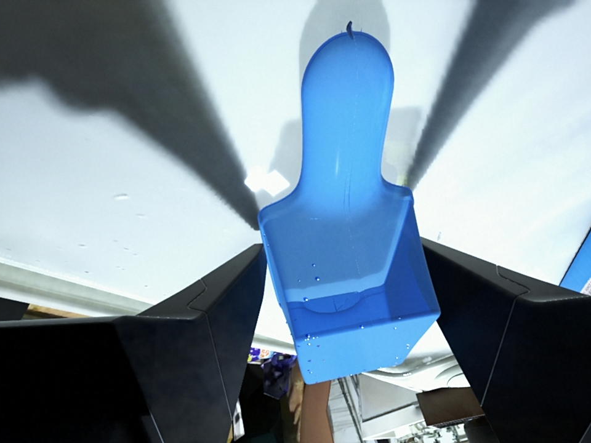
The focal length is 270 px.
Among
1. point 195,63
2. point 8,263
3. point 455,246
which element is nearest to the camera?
point 195,63

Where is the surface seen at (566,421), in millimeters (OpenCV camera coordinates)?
(52, 38, 47)

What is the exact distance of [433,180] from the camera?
0.356 ft

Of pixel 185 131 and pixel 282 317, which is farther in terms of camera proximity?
pixel 282 317

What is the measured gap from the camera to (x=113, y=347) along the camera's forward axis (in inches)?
1.52

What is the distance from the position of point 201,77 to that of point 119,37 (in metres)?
0.02

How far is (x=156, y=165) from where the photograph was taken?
0.09 metres

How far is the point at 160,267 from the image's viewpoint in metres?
0.12

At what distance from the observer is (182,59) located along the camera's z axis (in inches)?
2.69

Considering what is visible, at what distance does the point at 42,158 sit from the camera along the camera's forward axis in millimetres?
82

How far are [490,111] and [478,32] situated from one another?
1.11 inches

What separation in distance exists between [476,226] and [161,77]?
151mm

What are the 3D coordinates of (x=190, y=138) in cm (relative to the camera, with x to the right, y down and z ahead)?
(-3.0, -2.5, 8.3)

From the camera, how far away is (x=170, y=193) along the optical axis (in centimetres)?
9.6

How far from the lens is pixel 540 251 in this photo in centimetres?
16.9

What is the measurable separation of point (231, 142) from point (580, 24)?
0.11 m
